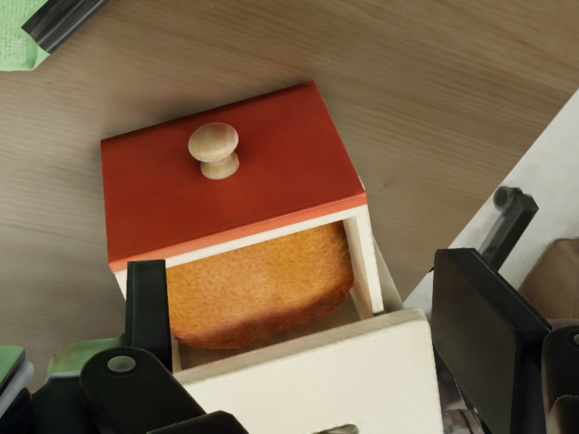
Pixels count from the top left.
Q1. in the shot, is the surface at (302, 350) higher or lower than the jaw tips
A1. lower

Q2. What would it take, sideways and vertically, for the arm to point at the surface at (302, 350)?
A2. 1.6 inches to the right and 4.9 inches down

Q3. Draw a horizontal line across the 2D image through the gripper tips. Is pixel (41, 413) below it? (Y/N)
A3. Y

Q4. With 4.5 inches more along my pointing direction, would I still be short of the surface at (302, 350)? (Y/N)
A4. Y

